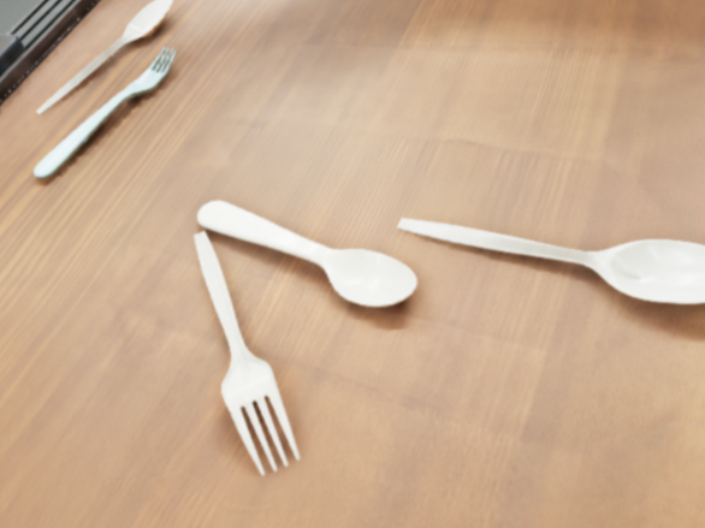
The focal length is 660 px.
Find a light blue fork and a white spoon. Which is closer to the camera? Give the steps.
Light blue fork: pixel (63, 152), depth ≈ 52.0 cm
White spoon: pixel (674, 283), depth ≈ 30.7 cm
Depths: 30.7 < 52.0
Answer: white spoon
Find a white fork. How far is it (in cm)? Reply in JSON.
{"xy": [254, 374], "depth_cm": 32.8}
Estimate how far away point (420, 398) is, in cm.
31.0
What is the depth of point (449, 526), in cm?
27.1
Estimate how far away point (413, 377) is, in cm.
31.9
